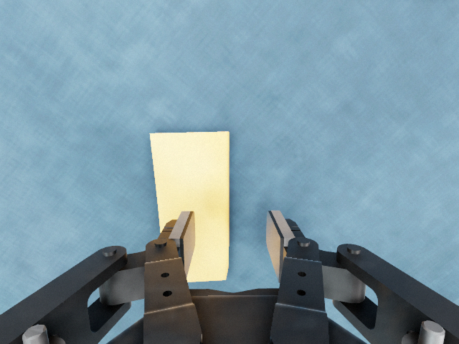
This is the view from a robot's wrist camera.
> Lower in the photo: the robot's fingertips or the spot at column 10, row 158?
the robot's fingertips
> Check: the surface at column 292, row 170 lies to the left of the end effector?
no
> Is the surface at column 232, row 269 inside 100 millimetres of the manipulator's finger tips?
yes
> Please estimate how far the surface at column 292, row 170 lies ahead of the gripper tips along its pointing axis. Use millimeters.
approximately 21 millimetres
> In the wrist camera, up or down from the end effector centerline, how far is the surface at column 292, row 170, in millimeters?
30 millimetres up
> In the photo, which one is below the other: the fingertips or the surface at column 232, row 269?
the surface at column 232, row 269
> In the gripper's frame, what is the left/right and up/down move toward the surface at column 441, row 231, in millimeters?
144 millimetres to the right; 16 millimetres down
